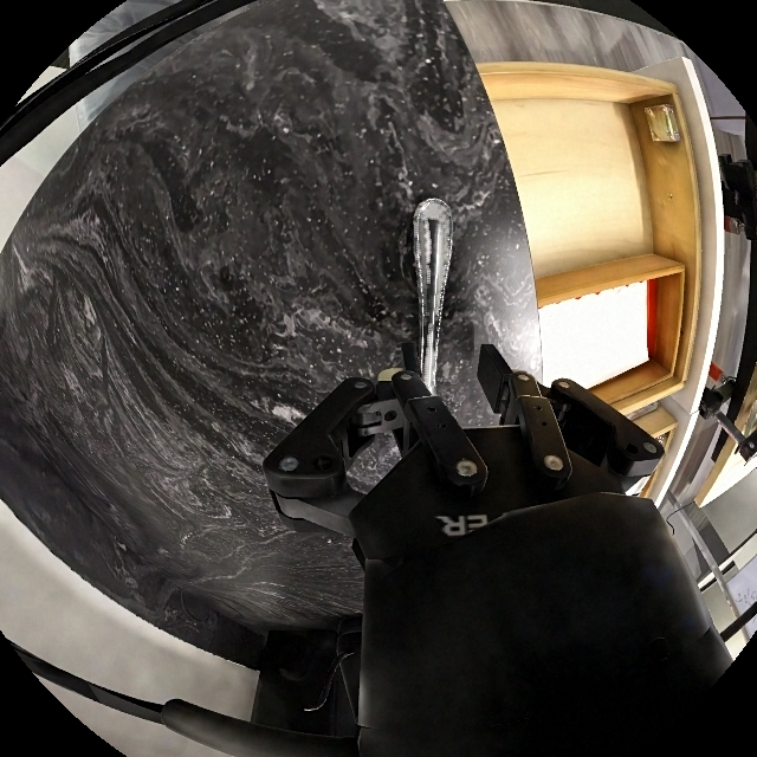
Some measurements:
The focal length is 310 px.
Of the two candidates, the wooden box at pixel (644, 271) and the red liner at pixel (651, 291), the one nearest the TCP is the wooden box.
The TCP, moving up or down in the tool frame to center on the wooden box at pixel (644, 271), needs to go 2.3 inches up.
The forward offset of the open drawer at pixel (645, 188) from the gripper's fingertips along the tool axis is 6.6 inches.
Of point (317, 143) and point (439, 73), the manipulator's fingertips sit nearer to point (317, 143).
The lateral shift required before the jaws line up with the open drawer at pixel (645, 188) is 11.1 inches to the right.
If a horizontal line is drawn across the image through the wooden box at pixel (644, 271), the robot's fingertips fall below it.
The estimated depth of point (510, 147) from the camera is 9.1 inches.
